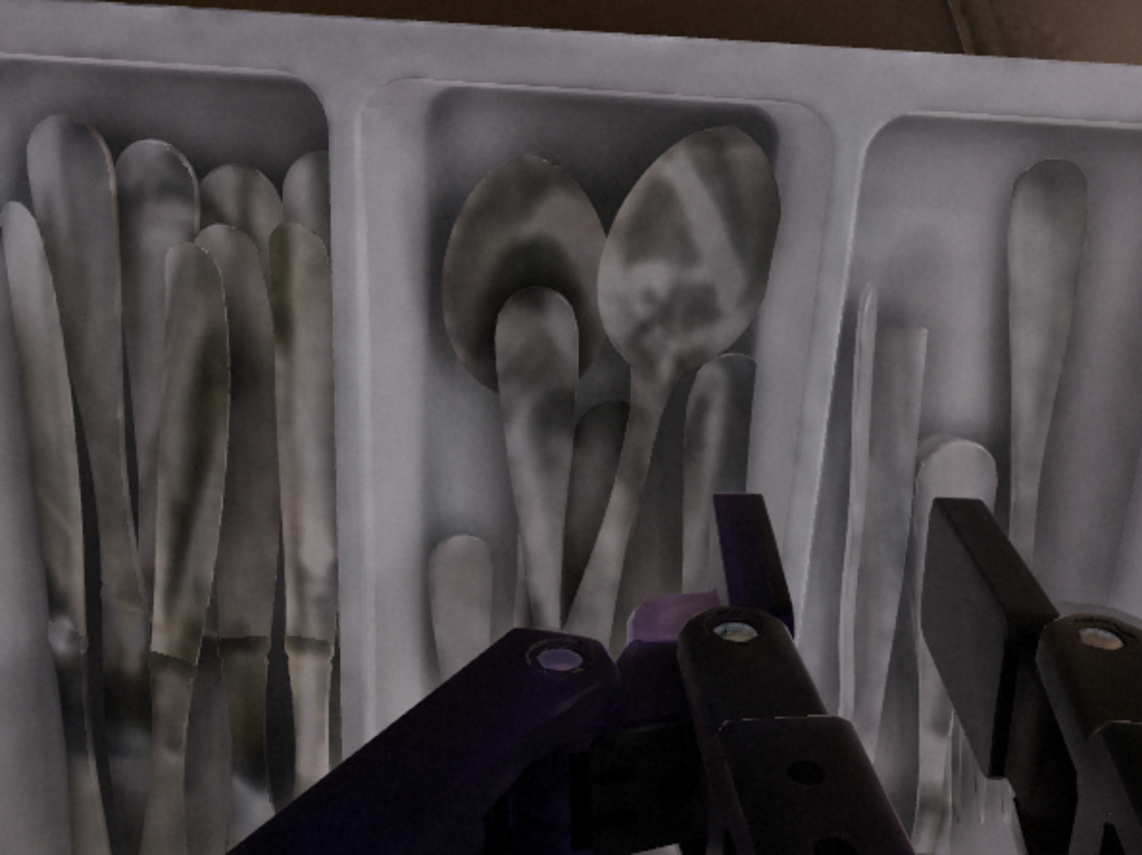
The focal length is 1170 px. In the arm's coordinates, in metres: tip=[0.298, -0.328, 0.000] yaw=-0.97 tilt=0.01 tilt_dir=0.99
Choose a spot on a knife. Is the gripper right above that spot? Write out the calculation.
Knife: pixel (195, 333)
Going straight down, the gripper lands at: (778, 388)
Gap right in the picture ≈ -0.126 m
Gap up in the picture ≈ 0.007 m
Picture right, in the arm's axes = (cos(yaw), sin(yaw)) = (cos(-0.97), sin(-0.97)) = (0.565, -0.825)
Picture up, in the arm's axes = (-sin(yaw), cos(yaw)) = (0.825, 0.565)
Move = gap right · picture right + gap up · picture up = -0.126 · (0.565, -0.825) + 0.007 · (0.825, 0.565) = (-0.065, 0.108) m
Goal = tip + move = (0.298, -0.328) + (-0.065, 0.108) = (0.233, -0.220) m
Distance to move = √((-0.065)² + 0.108²) = 0.126 m
Lined up (within 0.02 m)? 0.126 ≥ 0.02, so no
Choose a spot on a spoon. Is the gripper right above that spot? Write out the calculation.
Spoon: pixel (666, 304)
Going straight down, the gripper lands at: (778, 388)
Gap right in the picture ≈ -0.025 m
Gap up in the picture ≈ 0.012 m
Picture right, in the arm's axes = (cos(yaw), sin(yaw)) = (cos(-0.97), sin(-0.97)) = (0.565, -0.825)
Picture up, in the arm's axes = (-sin(yaw), cos(yaw)) = (0.825, 0.565)
Move = gap right · picture right + gap up · picture up = -0.025 · (0.565, -0.825) + 0.012 · (0.825, 0.565) = (-0.004, 0.027) m
Goal = tip + move = (0.298, -0.328) + (-0.004, 0.027) = (0.294, -0.301) m
Distance to move = √((-0.004)² + 0.027²) = 0.027 m
Lined up (within 0.02 m)? 0.027 ≥ 0.02, so no
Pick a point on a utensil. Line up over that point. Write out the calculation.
Utensil: pixel (862, 331)
Going straight down, the gripper lands at: (778, 388)
Gap right in the picture ≈ 0.017 m
Gap up in the picture ≈ 0.011 m
Picture right, in the arm's axes = (cos(yaw), sin(yaw)) = (cos(-0.97), sin(-0.97)) = (0.565, -0.825)
Picture up, in the arm's axes = (-sin(yaw), cos(yaw)) = (0.825, 0.565)
Move = gap right · picture right + gap up · picture up = 0.017 · (0.565, -0.825) + 0.011 · (0.825, 0.565) = (0.019, -0.008) m
Goal = tip + move = (0.298, -0.328) + (0.019, -0.008) = (0.317, -0.336) m
Distance to move = √(0.019² + (-0.008)²) = 0.021 m
Lined up before the move (within 0.02 m)? 0.021 ≥ 0.02, so no
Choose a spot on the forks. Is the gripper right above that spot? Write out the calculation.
Forks: pixel (1050, 196)
Going straight down, the gripper lands at: (778, 388)
Gap right in the picture ≈ 0.058 m
Gap up in the picture ≈ 0.038 m
Picture right, in the arm's axes = (cos(yaw), sin(yaw)) = (cos(-0.97), sin(-0.97)) = (0.565, -0.825)
Picture up, in the arm's axes = (-sin(yaw), cos(yaw)) = (0.825, 0.565)
Move = gap right · picture right + gap up · picture up = 0.058 · (0.565, -0.825) + 0.038 · (0.825, 0.565) = (0.064, -0.026) m
Goal = tip + move = (0.298, -0.328) + (0.064, -0.026) = (0.362, -0.354) m
Distance to move = √(0.064² + (-0.026)²) = 0.069 m
Lined up (within 0.02 m)? 0.069 ≥ 0.02, so no
